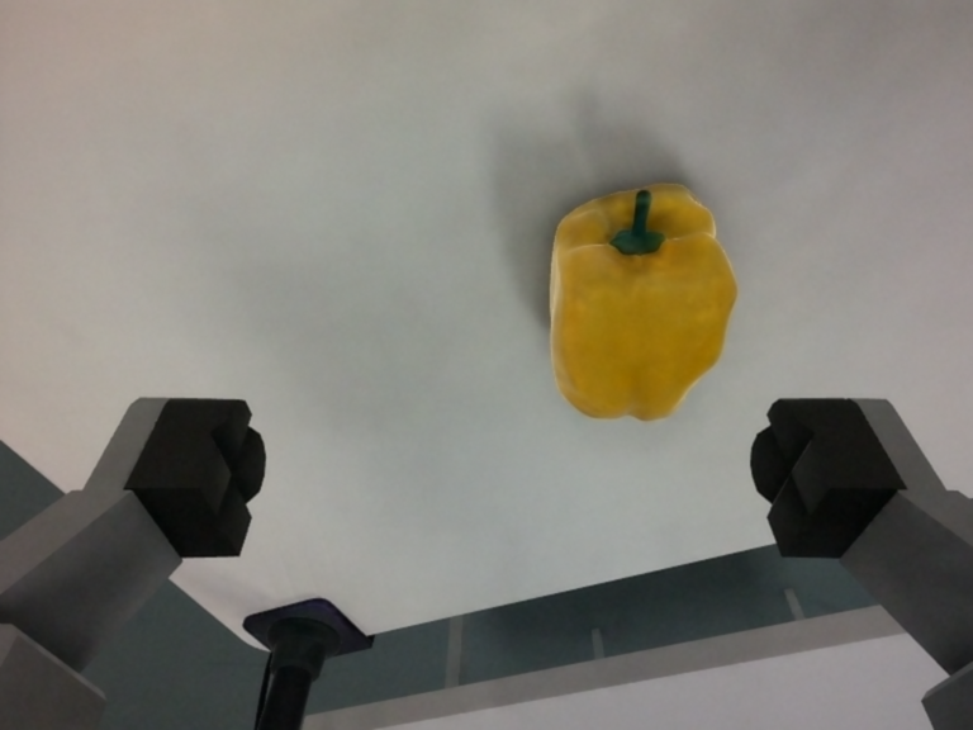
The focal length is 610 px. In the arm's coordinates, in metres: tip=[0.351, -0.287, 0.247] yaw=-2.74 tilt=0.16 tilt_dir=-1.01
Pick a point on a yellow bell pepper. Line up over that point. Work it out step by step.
Yellow bell pepper: at (667, 276)
Spot straight below the gripper: (506, 120)
Gap right in the image ≈ 0.056 m
Gap up in the image ≈ -0.036 m
Image right, in the arm's axes = (cos(yaw), sin(yaw)) = (cos(-2.74), sin(-2.74)) = (-0.920, -0.391)
Image up, in the arm's axes = (-sin(yaw), cos(yaw)) = (0.391, -0.920)
Move = gap right · image right + gap up · image up = 0.056 · (-0.920, -0.391) + (-0.036) · (0.391, -0.920) = (-0.066, 0.011) m
Goal = tip + move = (0.351, -0.287) + (-0.066, 0.011) = (0.285, -0.276) m
Distance to move = √((-0.066)² + 0.011²) = 0.067 m
Lined up already (within 0.02 m)? 0.067 ≥ 0.02, so no
